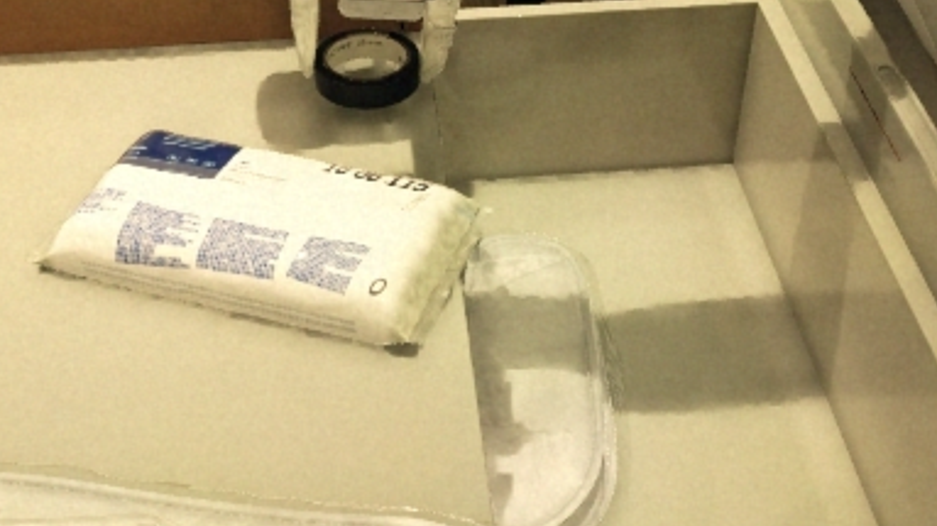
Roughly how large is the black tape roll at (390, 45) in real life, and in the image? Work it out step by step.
Actual span ≈ 6.1 cm
Edges: (313, 69), (420, 69)
Span in pixels = 420 - 313 = 107 px
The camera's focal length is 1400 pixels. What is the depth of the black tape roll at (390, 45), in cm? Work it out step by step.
Distance from the camera = focal length * actual span / span in pixels = 1400 * 6.1 / 107 = 79.8 cm
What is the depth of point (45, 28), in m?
0.855
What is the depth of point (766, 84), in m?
1.004
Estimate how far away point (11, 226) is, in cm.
74.0
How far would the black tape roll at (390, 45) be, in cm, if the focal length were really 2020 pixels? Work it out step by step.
Distance from the camera = focal length * actual span / span in pixels = 2020 * 6.1 / 107 = 115.2 cm
